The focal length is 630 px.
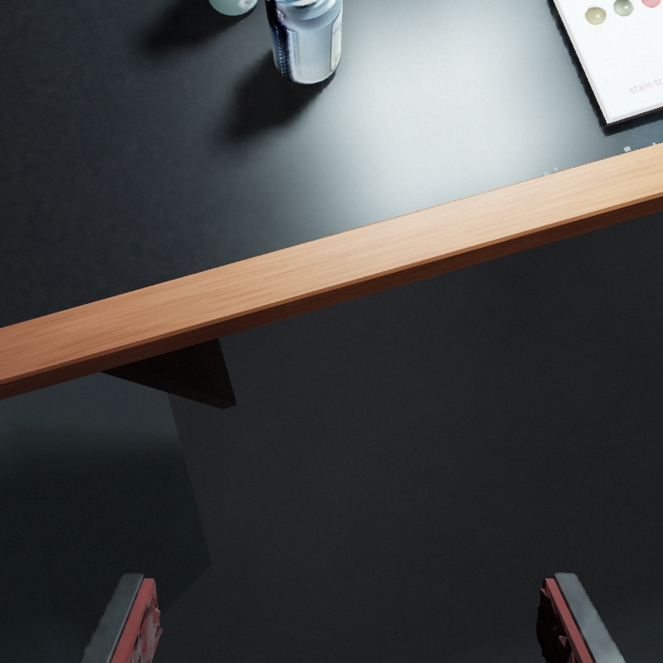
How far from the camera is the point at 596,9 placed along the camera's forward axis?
0.960 feet

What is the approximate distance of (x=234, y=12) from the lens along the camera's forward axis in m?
0.295

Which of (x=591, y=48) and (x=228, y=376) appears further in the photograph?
(x=228, y=376)

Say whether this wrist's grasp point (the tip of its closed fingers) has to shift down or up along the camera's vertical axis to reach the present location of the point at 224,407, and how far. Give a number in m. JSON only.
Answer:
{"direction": "down", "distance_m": 0.055}

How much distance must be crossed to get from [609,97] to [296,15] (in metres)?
0.145

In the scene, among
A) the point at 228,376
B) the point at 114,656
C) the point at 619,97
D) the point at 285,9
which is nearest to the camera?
the point at 114,656

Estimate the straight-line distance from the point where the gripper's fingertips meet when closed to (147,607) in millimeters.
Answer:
45

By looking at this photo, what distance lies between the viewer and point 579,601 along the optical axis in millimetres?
135

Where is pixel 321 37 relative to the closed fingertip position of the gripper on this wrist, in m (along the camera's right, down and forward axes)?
(-0.008, -0.184, 0.113)

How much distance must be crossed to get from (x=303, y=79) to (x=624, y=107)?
145 mm

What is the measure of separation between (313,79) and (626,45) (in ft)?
0.473

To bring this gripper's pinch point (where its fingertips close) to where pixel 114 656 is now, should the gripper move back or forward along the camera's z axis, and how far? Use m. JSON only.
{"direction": "back", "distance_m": 0.024}

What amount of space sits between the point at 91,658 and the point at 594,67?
0.297 metres

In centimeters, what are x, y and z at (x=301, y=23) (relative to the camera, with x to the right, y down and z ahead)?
(-1.2, -12.2, 24.9)

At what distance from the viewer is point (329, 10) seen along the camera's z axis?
249 mm

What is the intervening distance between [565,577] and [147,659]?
0.094 meters

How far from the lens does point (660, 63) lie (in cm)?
28.6

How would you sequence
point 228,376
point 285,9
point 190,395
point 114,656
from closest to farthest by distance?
1. point 114,656
2. point 285,9
3. point 190,395
4. point 228,376

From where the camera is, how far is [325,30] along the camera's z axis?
256 mm

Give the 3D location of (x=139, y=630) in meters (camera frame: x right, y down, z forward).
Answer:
(-0.040, 0.062, 0.131)

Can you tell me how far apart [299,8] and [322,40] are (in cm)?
1.8

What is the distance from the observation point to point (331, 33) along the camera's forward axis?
0.261 m

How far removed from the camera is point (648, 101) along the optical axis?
0.283 metres

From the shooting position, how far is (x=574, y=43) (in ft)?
0.956

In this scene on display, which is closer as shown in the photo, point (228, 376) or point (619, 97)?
point (619, 97)

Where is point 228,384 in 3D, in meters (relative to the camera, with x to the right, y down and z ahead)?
(-0.161, 0.083, 0.981)

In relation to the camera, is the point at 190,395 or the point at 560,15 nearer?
the point at 560,15
